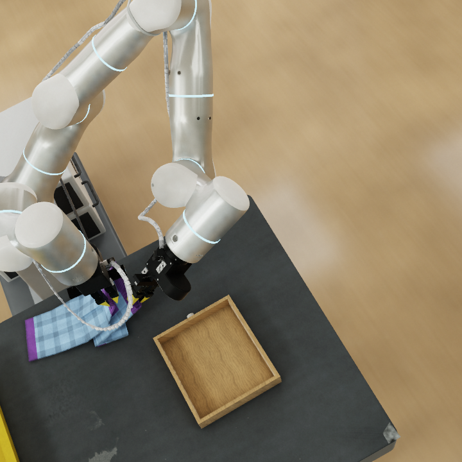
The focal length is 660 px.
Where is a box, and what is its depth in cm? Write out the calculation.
Position in the image: (202, 367)
Edge pixels: (188, 314), (241, 404)
Size in pixels = sqrt((241 - 188)^2 + (404 - 314)^2) = 104 px
Physical size ≈ 25.2 cm
Distance from the camera = focal length * physical size / size in pixels = 660 * 25.2 / 104 = 159.9 cm
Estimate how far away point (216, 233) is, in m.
1.408
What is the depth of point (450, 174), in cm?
252.3
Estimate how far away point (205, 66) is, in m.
1.455
